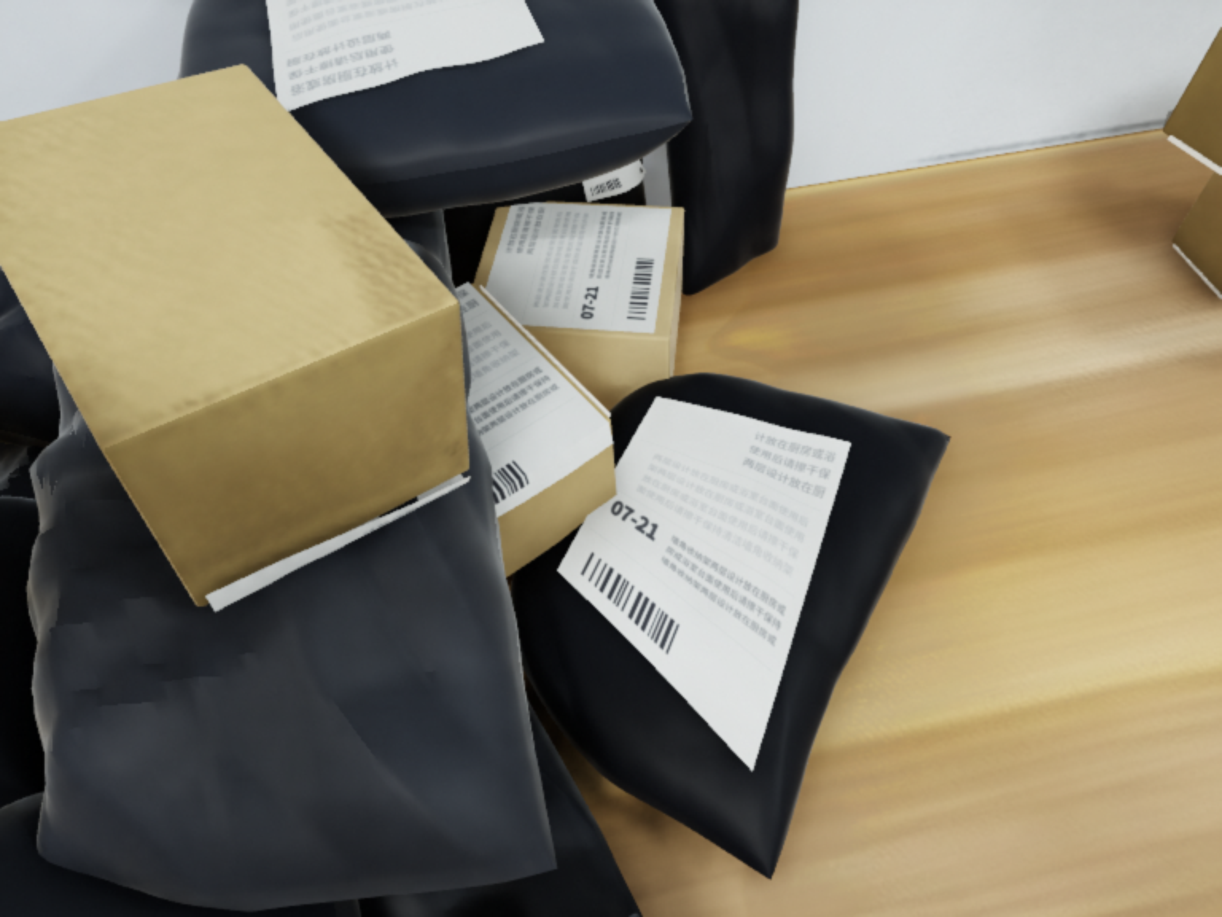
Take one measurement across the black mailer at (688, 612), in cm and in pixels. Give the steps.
True span ≈ 21.0 cm
Edges: (617, 786), (780, 388)
Span in pixels = √((780 - 617)² + (786 - 388)²) = 430 px
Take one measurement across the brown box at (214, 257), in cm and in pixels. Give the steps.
True span ≈ 15.1 cm
Edges: (125, 92), (365, 534)
Span in pixels = √((365 - 125)² + (534 - 92)²) = 503 px
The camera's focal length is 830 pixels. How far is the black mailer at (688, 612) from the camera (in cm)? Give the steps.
Depth = focal length × true span / span in pixels = 830 × 21.0 / 430 = 40.5 cm
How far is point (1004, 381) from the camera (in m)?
0.478
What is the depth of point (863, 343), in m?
0.500
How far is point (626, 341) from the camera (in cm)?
42.2
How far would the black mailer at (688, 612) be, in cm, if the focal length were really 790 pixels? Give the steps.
Depth = focal length × true span / span in pixels = 790 × 21.0 / 430 = 38.6 cm
